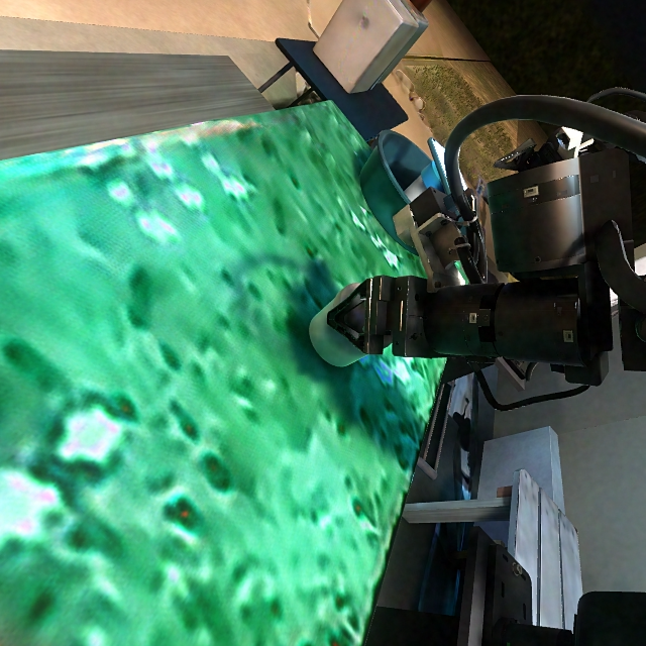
1. Who's farther from the camera here, point [535, 96] or the metal grate @ [428, 468]?
(A) point [535, 96] (B) the metal grate @ [428, 468]
B
2. What's the range from the camera to point [431, 406]?
(A) 18.8 inches (B) 27.2 inches
A
3. From where the camera stands, is point [606, 275] or point [308, 299] closer?
(A) point [308, 299] (B) point [606, 275]
B
4. Could you estimate how far point [584, 214] is from the camera?
(A) 7.8 inches (B) 16.5 inches
A
5. Find the depth of point [402, 10].
(A) 22.8 inches (B) 102.1 inches (C) 48.2 inches (D) 216.3 inches
C
6. Please report the distance between the lens and point [256, 173].
(A) 39.1 inches (B) 18.5 inches
B
